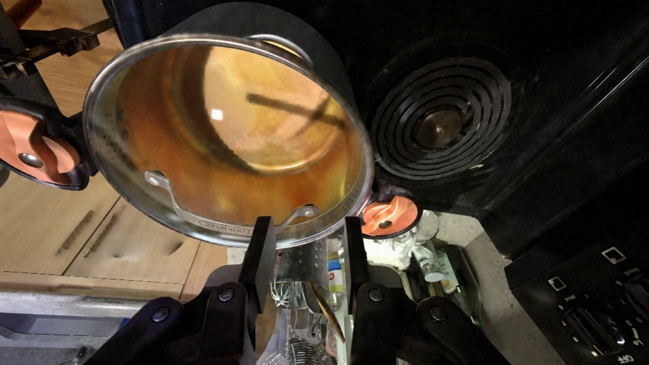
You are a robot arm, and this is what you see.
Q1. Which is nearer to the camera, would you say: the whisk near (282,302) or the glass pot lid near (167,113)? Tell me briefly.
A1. The glass pot lid, by the look of it.

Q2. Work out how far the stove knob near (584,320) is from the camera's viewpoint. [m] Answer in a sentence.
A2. The camera is 0.292 m from the stove knob near (584,320).

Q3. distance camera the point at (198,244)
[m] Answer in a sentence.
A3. It's roughly 1.103 m from the lens.

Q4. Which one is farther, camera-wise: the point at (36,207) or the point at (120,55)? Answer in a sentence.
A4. The point at (36,207) is deeper.

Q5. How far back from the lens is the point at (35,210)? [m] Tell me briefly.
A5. Depth: 1.036 m.

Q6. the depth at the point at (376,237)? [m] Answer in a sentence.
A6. The camera is 0.271 m from the point at (376,237).

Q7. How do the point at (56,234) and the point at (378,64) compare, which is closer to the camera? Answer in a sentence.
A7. The point at (378,64) is closer.

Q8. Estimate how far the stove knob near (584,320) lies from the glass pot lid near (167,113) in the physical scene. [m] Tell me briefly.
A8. Roughly 0.466 m in a straight line.

